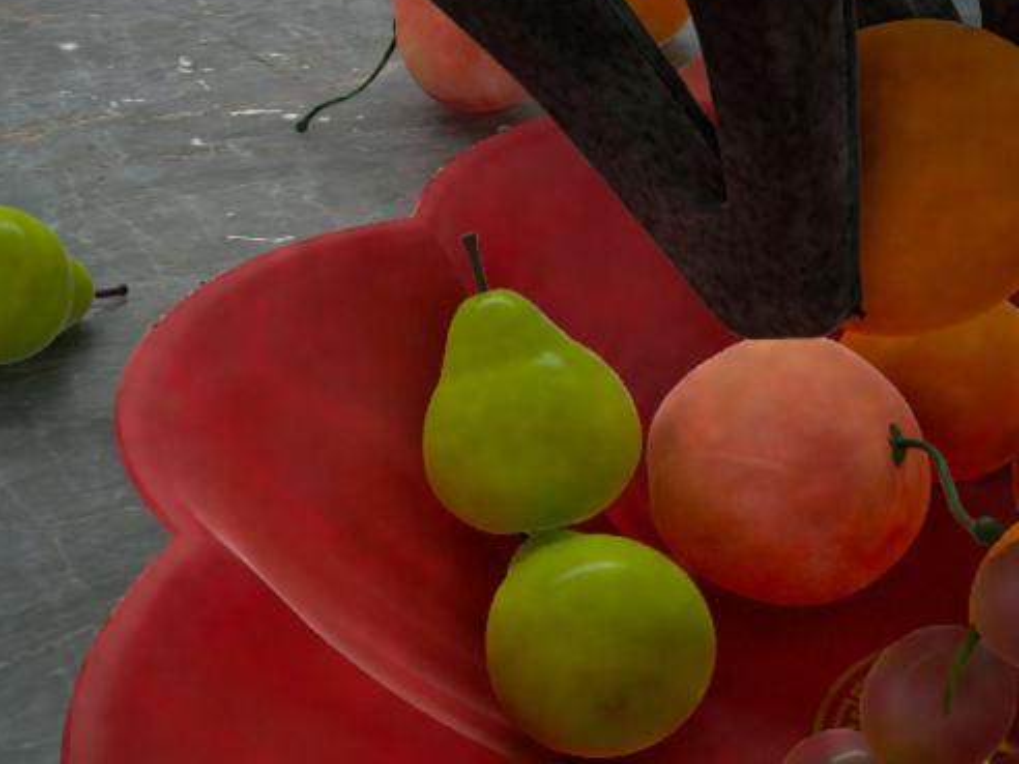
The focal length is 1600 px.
A grasp on the pink orange fake peach at (x=810, y=456) requires a jaw opening of about 3.9 cm.
